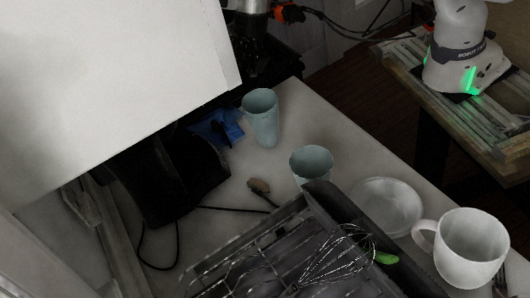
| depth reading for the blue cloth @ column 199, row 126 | 1.134 m |
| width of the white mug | 0.123 m |
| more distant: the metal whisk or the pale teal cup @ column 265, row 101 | the pale teal cup |
